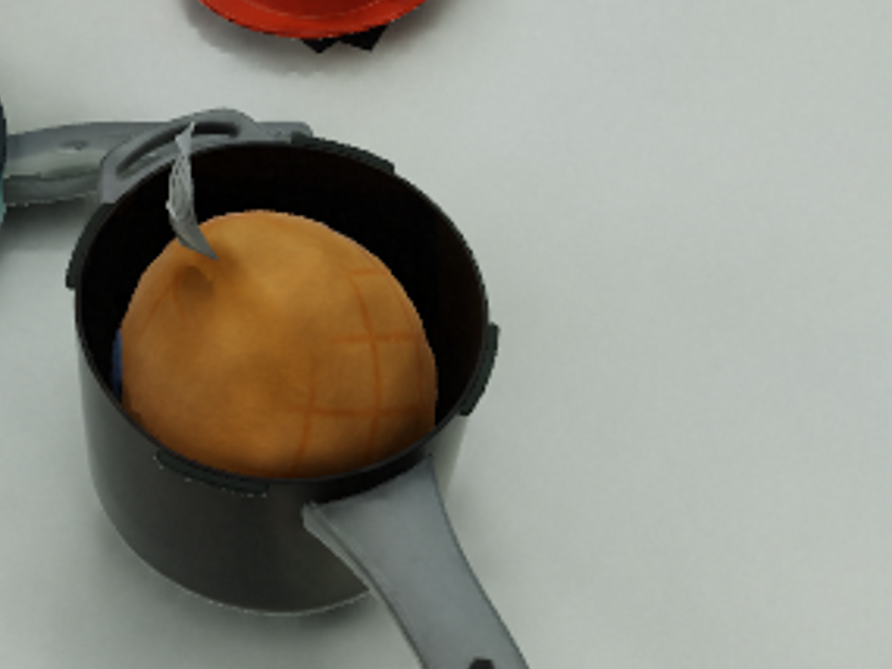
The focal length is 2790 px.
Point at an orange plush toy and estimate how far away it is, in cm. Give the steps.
Location: (239, 379)
Edge pixels: (181, 453), (340, 234)
Size in the image = √((340 - 181)² + (453 - 234)²) = 271 px
Physical size ≈ 7.2 cm
Distance from the camera = focal length × physical size / size in the image = 2790 × 7.2 / 271 = 74.1 cm
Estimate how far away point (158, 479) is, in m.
0.744
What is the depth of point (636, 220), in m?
0.881
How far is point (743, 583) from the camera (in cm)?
78.3
